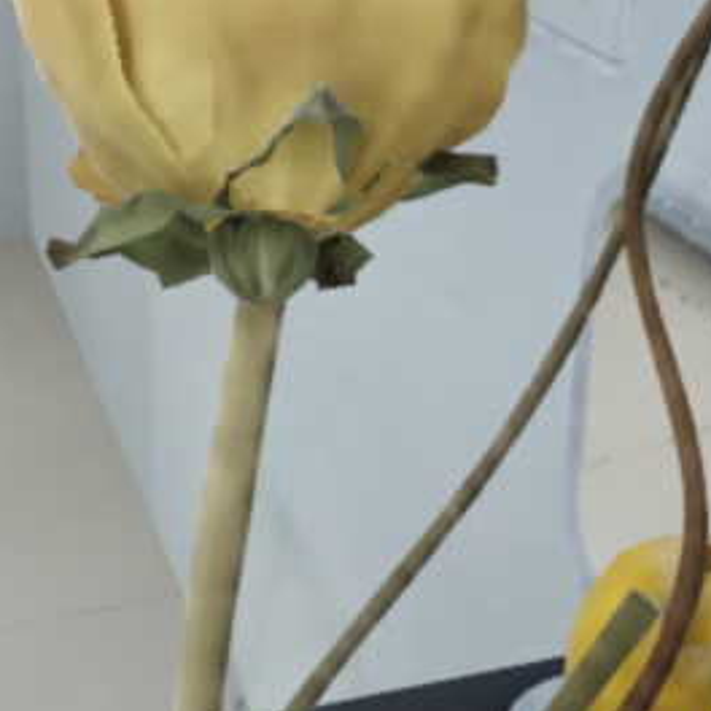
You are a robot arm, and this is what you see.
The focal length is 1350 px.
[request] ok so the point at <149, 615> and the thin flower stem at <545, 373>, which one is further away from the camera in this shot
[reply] point at <149, 615>
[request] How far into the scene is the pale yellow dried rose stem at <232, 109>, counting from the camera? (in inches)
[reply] 3.1
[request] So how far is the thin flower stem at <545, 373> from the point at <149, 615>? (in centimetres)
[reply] 165.6
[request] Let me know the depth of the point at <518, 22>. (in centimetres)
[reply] 9.1
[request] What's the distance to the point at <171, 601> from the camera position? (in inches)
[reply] 70.1
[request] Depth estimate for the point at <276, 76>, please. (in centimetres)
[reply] 7.9
